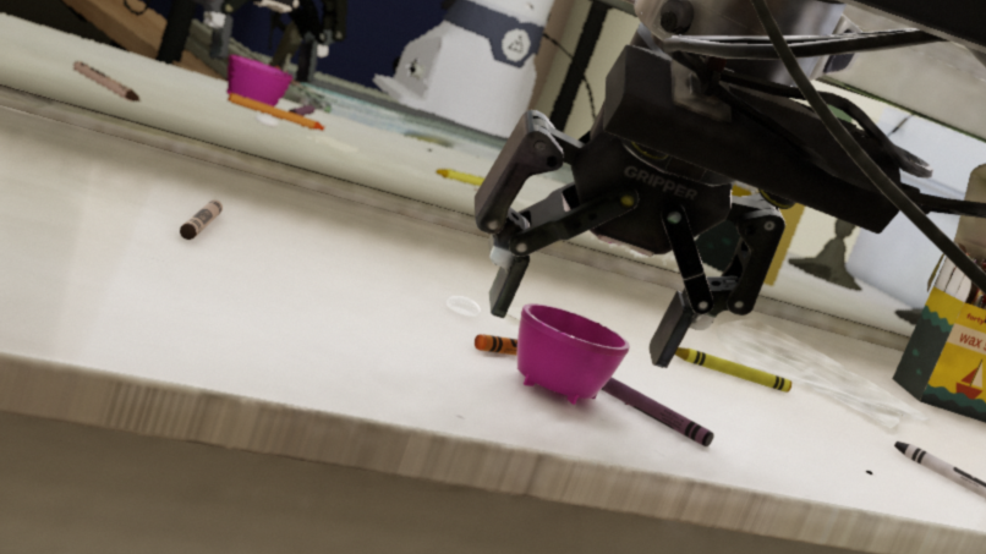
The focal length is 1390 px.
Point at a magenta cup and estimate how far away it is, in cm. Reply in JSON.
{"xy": [576, 356], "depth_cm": 70.4}
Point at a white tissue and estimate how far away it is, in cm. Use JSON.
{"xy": [746, 344], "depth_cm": 103.7}
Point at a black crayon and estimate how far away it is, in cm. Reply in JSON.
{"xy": [926, 459], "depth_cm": 88.2}
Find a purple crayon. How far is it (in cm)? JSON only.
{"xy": [625, 390], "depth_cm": 75.8}
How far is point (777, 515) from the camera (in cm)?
70.8
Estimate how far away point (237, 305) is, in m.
0.67
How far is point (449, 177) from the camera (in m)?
1.05
